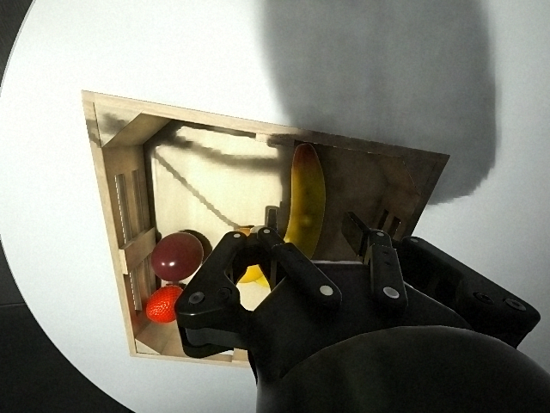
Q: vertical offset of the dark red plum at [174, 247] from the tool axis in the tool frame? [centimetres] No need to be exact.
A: Down 4 centimetres
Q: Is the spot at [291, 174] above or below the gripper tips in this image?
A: Above
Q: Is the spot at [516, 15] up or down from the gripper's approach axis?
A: Up
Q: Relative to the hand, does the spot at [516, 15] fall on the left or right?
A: Right
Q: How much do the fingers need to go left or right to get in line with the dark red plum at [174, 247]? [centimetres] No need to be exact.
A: Left 14 centimetres
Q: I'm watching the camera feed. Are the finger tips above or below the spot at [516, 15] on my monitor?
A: Below
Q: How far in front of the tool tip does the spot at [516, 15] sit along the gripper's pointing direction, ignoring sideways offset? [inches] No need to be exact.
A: 2 inches
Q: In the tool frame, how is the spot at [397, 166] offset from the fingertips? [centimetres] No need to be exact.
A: Right 8 centimetres, up 5 centimetres, forward 1 centimetre
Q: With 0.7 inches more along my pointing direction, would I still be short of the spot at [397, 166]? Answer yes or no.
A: No
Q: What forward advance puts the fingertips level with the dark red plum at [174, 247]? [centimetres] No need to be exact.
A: 1 centimetre
